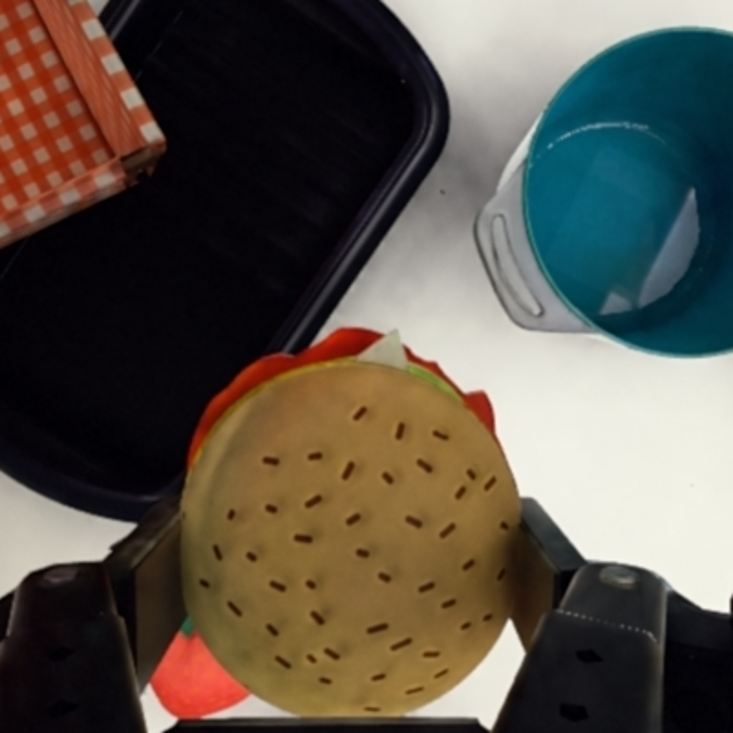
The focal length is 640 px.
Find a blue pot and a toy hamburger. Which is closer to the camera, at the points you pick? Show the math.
Blue pot: at (622, 170), depth ≈ 29.7 cm
Toy hamburger: at (392, 501), depth ≈ 10.6 cm
Compare the depths: 10.6 < 29.7
Closer to the camera: toy hamburger
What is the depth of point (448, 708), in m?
0.302
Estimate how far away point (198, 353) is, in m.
0.299
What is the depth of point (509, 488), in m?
0.117
